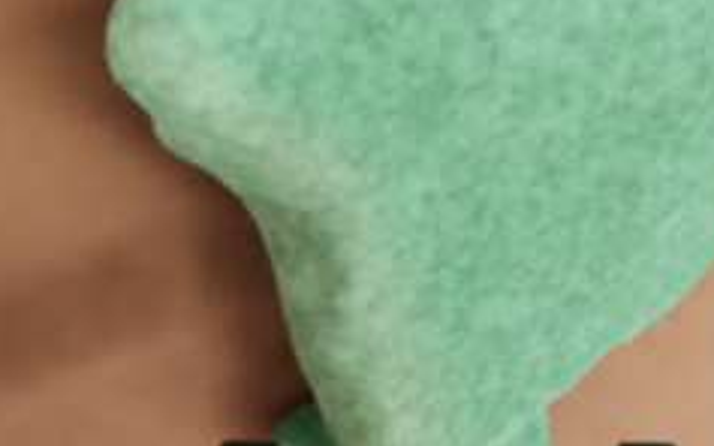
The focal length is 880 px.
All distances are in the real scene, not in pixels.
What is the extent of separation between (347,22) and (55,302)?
77 millimetres

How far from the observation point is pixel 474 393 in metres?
0.167

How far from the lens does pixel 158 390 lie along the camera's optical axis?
0.183 m

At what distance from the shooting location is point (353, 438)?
0.164 m

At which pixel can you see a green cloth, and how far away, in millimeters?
(601,79), 145 millimeters

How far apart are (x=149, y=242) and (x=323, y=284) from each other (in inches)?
1.40

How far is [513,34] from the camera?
133 millimetres

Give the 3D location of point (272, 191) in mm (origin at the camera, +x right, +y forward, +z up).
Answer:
(-12, 134, 5)

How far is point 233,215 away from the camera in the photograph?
0.163 m

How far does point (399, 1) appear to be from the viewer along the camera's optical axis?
11.9cm

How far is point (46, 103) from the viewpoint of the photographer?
0.138 m

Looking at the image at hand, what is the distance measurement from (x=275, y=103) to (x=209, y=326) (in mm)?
72

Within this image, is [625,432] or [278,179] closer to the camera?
[278,179]

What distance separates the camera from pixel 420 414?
16.2 centimetres

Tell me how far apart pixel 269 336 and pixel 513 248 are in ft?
0.189

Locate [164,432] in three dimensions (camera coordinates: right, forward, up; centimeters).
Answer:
(-3.8, 19.1, -4.2)
